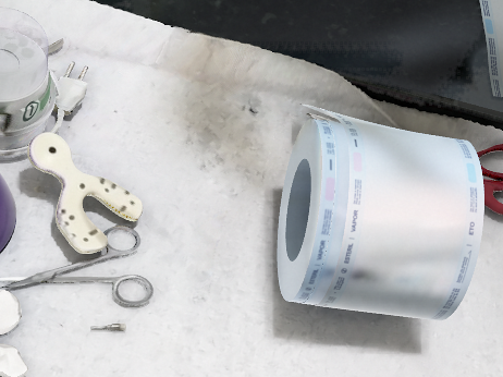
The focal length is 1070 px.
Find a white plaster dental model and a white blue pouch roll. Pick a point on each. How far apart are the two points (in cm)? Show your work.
White plaster dental model: pixel (2, 307), depth ~ 78.4 cm
White blue pouch roll: pixel (406, 197), depth ~ 72.3 cm
Offset across the image ~ 29.2 cm
Depth offset = 78.4 - 72.3 = 6.1 cm
Straight-line distance = sqrt(offset across the image**2 + depth offset**2) = sqrt(29.2**2 + 6.1**2) = 29.8 cm
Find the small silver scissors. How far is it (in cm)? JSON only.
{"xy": [40, 277], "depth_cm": 80.7}
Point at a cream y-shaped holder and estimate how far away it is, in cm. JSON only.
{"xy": [83, 240], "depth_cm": 80.8}
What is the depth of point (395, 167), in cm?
73.1
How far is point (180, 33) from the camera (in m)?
0.933
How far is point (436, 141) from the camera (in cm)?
76.1
